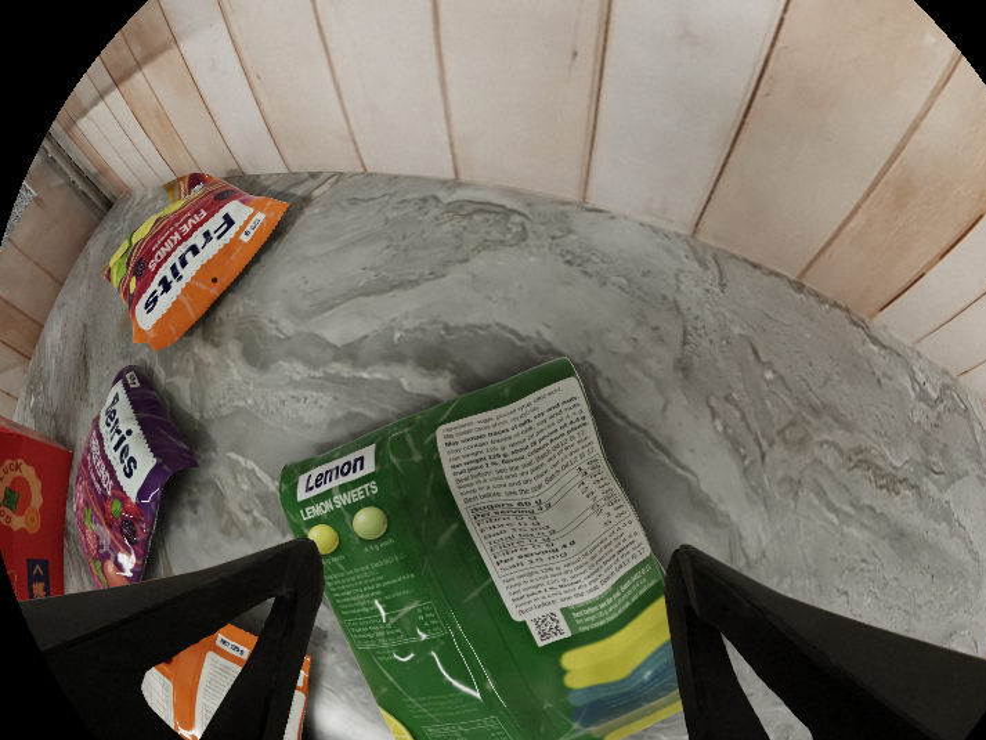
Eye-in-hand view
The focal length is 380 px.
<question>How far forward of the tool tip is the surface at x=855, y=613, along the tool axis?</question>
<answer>~0.019 meters</answer>
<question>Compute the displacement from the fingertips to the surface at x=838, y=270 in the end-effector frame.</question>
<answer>right: 0.187 meters / up: 0.086 meters / forward: 0.108 meters</answer>
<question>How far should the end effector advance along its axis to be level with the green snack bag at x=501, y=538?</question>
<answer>~0.031 meters</answer>
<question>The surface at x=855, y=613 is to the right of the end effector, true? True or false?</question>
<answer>true</answer>
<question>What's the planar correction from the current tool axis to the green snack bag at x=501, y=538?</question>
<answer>right: 0.001 meters / down: 0.013 meters</answer>
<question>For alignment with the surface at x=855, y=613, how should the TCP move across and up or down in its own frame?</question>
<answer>right: 0.175 meters / down: 0.077 meters</answer>
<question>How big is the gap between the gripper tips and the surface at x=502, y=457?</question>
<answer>~0.047 meters</answer>
